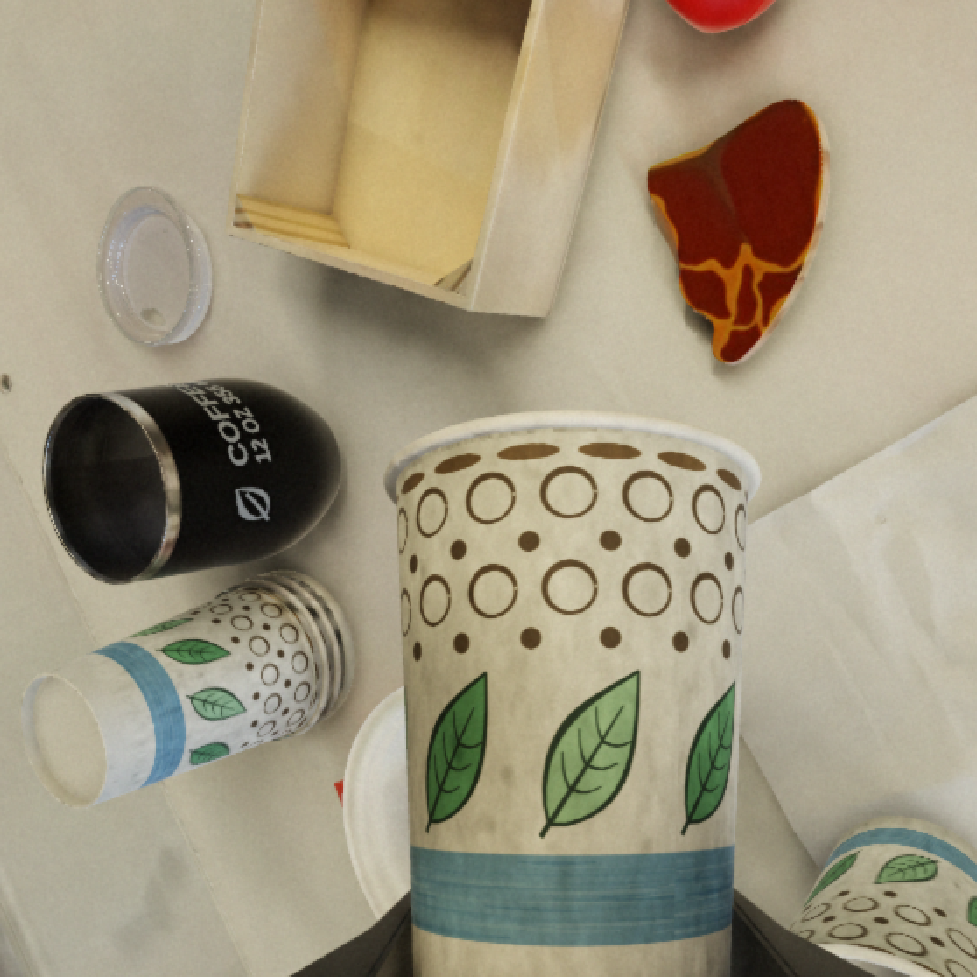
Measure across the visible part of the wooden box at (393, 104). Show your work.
Actual size ≈ 14.7 cm
Edge pixels: (245, 84), (596, 132)
Size in the image = sqrt((596 - 245)^2 + (132 - 84)^2) = 354 px
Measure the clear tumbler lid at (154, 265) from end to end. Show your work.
Actual size ≈ 8.5 cm
Edge pixels: (154, 186), (154, 346)
Size in the image = 346 - 186 = 160 px
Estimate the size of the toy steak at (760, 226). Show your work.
Actual size ≈ 6.4 cm
Edge pixels: (715, 140), (796, 294)
Size in the image = sqrt((796 - 715)^2 + (294 - 140)^2) = 174 px
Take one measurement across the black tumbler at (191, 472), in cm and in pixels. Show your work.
Actual size ≈ 8.1 cm
Edge pixels: (179, 383), (205, 569)
Size in the image = sqrt((205 - 179)^2 + (569 - 383)^2) = 188 px
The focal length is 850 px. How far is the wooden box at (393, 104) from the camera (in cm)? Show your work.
Distance from the camera = focal length * actual size / size in the image = 850 * 14.7 / 354 = 35.3 cm
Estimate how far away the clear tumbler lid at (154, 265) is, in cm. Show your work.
Distance from the camera = focal length * actual size / size in the image = 850 * 8.5 / 160 = 45.2 cm
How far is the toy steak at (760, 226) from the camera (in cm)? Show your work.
Distance from the camera = focal length * actual size / size in the image = 850 * 6.4 / 174 = 31.3 cm
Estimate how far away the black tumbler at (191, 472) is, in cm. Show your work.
Distance from the camera = focal length * actual size / size in the image = 850 * 8.1 / 188 = 36.6 cm
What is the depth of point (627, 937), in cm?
14.4
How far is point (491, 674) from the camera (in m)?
0.158
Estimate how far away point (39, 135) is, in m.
0.514
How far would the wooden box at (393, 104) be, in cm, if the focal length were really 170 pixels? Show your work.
Distance from the camera = focal length * actual size / size in the image = 170 * 14.7 / 354 = 7.1 cm
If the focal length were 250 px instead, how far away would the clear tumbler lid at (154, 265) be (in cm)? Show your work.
Distance from the camera = focal length * actual size / size in the image = 250 * 8.5 / 160 = 13.3 cm
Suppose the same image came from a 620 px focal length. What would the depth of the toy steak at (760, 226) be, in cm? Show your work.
Distance from the camera = focal length * actual size / size in the image = 620 * 6.4 / 174 = 22.8 cm
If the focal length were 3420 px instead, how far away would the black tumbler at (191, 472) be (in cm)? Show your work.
Distance from the camera = focal length * actual size / size in the image = 3420 * 8.1 / 188 = 147.4 cm
